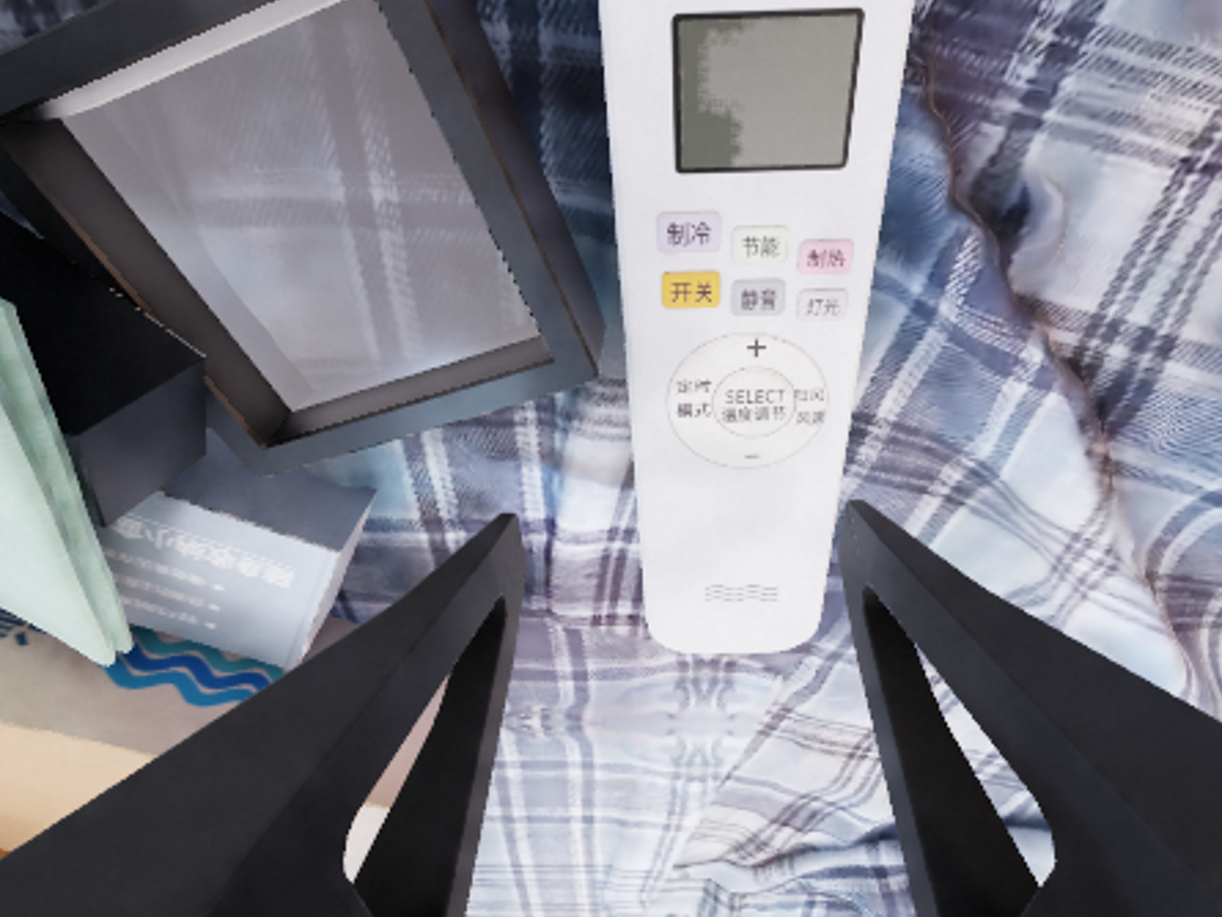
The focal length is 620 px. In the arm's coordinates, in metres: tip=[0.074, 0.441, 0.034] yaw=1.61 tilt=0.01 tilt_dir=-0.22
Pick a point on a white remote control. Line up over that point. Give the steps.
White remote control: pixel (734, 459)
Where the gripper would land: (679, 489)
Offset right in the image ≈ 0.010 m
Offset up in the image ≈ 0.009 m
Image right, in the arm's axes = (cos(yaw), sin(yaw)) = (cos(1.61), sin(1.61)) = (-0.039, 0.999)
Image up, in the arm's axes = (-sin(yaw), cos(yaw)) = (-0.999, -0.039)
Move = offset right × image right + offset up × image up = 0.010 × (-0.039, 0.999) + 0.009 × (-0.999, -0.039) = (-0.009, 0.010) m
Target = tip + move = (0.074, 0.441) + (-0.009, 0.010) = (0.065, 0.451) m
Length of the move = √((-0.009)² + 0.010²) = 0.013 m
Lined up before the move (within 0.02 m)? 0.013 < 0.02, so yes
